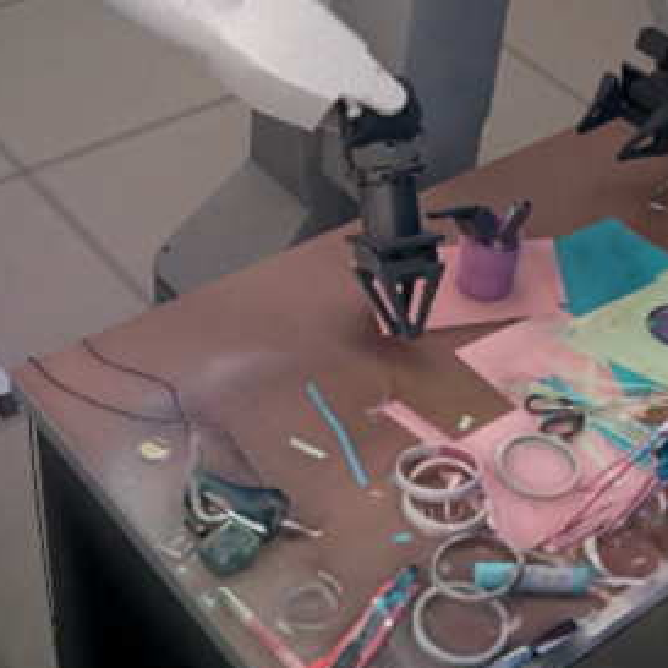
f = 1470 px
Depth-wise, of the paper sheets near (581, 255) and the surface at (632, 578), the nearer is the surface at (632, 578).
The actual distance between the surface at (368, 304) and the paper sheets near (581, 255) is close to 28 centimetres.
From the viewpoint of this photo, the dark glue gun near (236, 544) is 140 centimetres away.
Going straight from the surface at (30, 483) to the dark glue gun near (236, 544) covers 111 centimetres.
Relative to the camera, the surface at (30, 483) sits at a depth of 244 centimetres.
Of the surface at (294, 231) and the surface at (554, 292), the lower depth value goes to the surface at (554, 292).
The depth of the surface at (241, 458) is 152 centimetres.
